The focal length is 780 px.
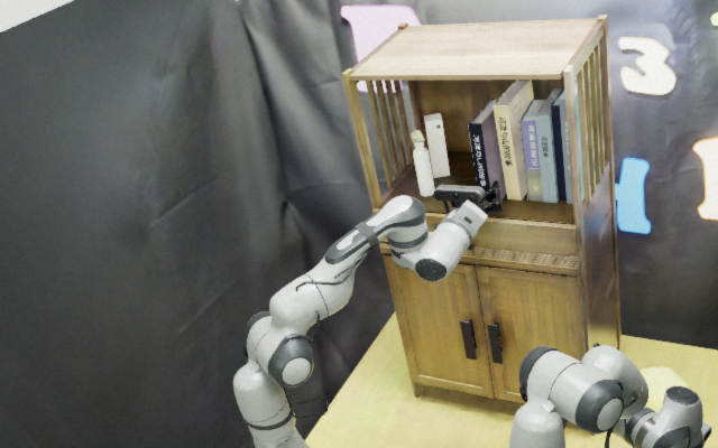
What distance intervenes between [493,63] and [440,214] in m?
0.43

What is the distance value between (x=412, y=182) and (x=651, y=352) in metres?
0.97

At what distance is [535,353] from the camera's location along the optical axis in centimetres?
156.8

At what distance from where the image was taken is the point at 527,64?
1.78 meters

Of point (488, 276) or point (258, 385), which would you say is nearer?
point (258, 385)

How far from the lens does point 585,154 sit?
188.0 centimetres

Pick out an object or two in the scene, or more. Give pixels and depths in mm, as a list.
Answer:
- white box [434,138]: 2155 mm
- light blue book [546,142]: 1897 mm
- navy book [559,170]: 1940 mm
- white bottle [423,165]: 2090 mm

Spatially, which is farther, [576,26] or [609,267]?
[609,267]

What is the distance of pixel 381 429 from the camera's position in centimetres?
242.5

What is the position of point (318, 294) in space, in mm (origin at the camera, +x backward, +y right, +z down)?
(-1731, -91, 155)

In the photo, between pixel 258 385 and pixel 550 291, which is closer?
pixel 258 385

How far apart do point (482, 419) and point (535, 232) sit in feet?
2.40

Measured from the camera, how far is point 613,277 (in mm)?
2284

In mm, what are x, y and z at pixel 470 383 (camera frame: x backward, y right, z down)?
(-2349, 335, 480)

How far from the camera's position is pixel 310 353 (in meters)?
1.72

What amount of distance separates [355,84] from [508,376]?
3.121 feet

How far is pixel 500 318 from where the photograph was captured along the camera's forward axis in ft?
7.06

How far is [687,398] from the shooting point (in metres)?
1.76
